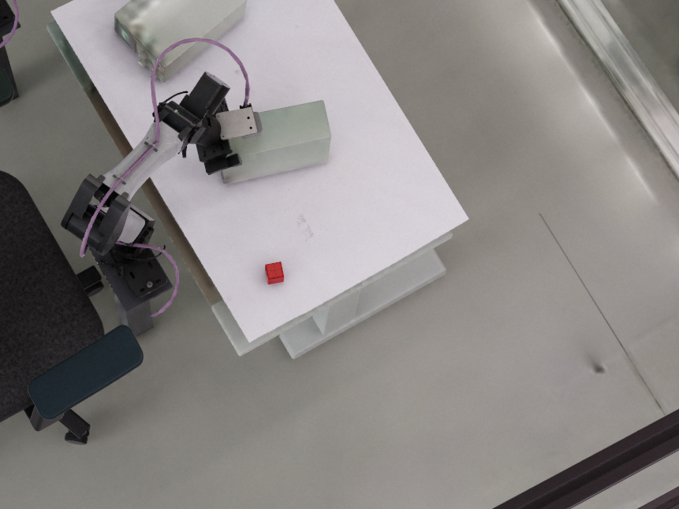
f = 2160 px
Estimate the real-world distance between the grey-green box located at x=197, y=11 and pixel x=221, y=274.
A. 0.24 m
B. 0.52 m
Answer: B
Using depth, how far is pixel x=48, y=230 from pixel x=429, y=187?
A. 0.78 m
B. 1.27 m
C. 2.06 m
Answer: A
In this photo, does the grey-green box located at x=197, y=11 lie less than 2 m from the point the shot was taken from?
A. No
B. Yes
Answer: A
